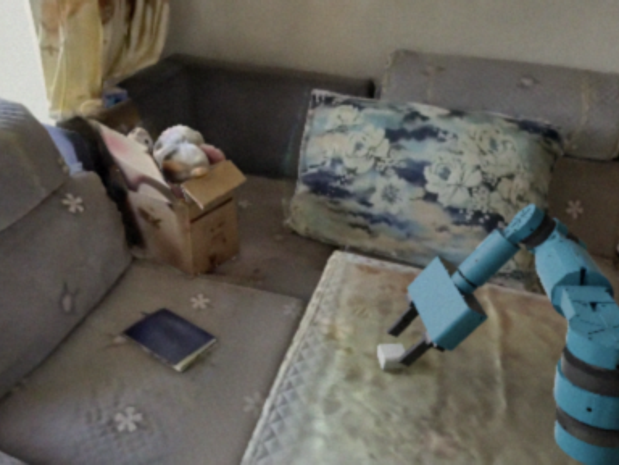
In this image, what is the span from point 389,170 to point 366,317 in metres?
0.812

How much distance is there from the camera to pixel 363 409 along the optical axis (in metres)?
0.858

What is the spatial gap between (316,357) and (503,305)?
1.410ft

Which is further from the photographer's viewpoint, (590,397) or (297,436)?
(297,436)

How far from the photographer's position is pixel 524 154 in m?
1.684

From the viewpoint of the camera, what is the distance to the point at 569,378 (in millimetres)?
556

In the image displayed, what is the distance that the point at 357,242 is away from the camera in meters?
1.783

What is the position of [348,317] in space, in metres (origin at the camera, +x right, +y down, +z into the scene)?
(0.078, 0.169, 1.041)

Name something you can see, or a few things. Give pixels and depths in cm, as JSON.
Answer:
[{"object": "cardboard box", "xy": [182, 173], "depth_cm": 145.9}, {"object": "dark blue notebook", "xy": [179, 335], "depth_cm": 139.3}]

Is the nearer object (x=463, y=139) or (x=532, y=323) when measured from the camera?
(x=532, y=323)

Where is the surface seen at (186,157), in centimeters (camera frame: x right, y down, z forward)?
(-35.5, -21.5, 147.2)

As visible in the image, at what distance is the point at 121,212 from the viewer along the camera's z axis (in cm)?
173.7

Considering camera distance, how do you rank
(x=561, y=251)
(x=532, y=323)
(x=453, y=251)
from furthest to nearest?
1. (x=453, y=251)
2. (x=532, y=323)
3. (x=561, y=251)

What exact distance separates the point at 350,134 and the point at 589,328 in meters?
1.365

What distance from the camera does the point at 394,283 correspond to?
1142 mm

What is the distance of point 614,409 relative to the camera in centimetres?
52.9

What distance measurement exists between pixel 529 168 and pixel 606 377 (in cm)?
127.0

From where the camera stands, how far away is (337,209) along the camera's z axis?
1.794 m
